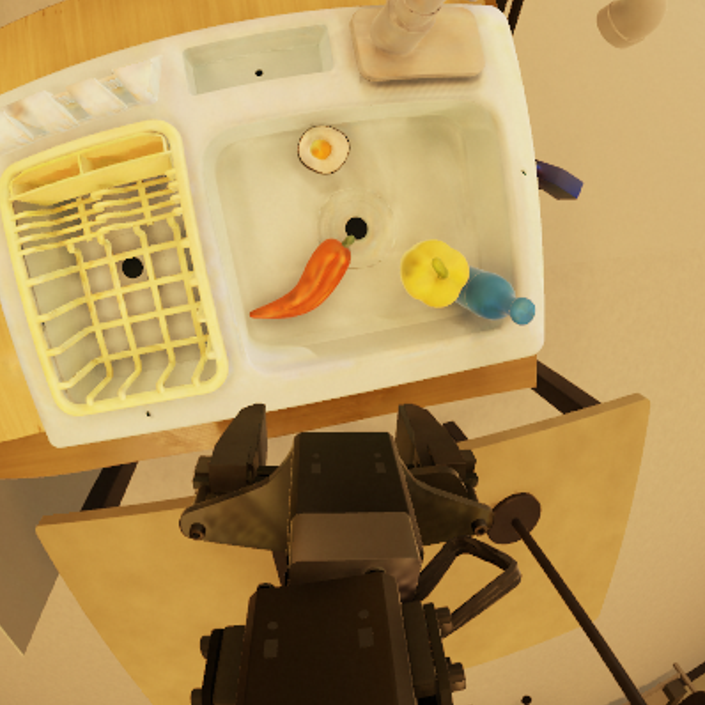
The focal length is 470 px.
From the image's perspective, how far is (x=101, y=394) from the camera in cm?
31.6

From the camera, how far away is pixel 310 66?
0.950 feet

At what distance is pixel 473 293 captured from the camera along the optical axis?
0.321 meters

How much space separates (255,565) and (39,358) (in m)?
0.345

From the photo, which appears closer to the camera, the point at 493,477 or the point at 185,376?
the point at 185,376

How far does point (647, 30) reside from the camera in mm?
136

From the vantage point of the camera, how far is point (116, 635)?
0.502 meters

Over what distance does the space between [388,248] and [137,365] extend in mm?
217

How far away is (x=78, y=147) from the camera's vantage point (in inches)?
9.44

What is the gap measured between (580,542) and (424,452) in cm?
57.2

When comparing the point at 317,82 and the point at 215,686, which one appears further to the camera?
the point at 317,82

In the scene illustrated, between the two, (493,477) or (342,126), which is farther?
(493,477)

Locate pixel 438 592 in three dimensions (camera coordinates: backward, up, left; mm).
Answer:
(-560, -314, -119)

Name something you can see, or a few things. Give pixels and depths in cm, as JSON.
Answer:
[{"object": "blue bottle", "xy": [482, 291], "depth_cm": 31.3}, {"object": "toy faucet", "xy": [410, 18], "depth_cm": 20.4}, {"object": "yellow dish rack", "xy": [94, 172], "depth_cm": 24.7}, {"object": "yellow bell pepper", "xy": [427, 271], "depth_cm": 30.6}, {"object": "red chili pepper", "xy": [319, 280], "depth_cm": 33.4}]

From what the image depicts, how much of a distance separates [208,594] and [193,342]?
1.125ft

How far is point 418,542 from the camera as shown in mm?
91

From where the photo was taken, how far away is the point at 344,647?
0.067m

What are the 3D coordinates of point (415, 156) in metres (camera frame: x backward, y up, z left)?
(-0.343, 0.152, -0.051)
